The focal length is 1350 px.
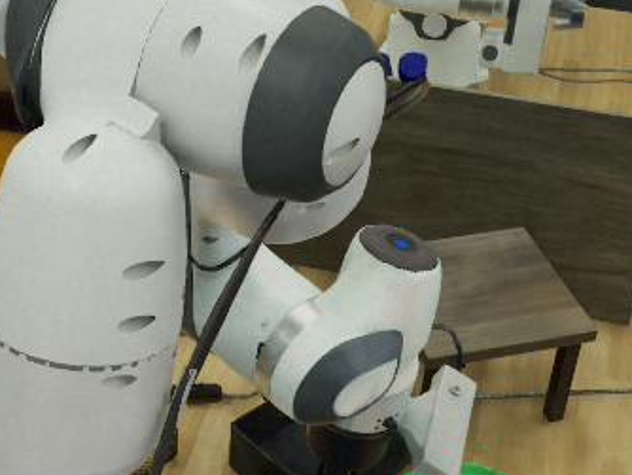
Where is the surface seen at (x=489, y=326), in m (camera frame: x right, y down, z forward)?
(0.190, 0.098, 1.486)

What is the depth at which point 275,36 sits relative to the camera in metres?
0.68

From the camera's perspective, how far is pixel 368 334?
105.4cm

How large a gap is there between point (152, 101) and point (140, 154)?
0.04 metres

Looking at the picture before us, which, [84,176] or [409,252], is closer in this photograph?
[84,176]

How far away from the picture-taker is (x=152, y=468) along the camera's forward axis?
72.4 cm

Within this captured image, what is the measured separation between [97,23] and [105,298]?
146mm

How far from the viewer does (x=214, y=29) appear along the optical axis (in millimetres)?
684

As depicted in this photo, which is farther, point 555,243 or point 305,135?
point 555,243

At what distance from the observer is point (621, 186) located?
162.5 cm

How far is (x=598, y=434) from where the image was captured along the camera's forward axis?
5.152 feet

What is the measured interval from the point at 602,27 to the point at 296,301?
1467 millimetres

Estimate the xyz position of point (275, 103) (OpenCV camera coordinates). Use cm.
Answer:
(-2.0, -6.6, 66.9)

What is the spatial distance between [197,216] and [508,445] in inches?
26.80

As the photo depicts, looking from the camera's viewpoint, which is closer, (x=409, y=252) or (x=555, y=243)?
(x=409, y=252)

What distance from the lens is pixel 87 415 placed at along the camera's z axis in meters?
0.70

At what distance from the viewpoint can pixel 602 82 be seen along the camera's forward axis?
7.282 feet
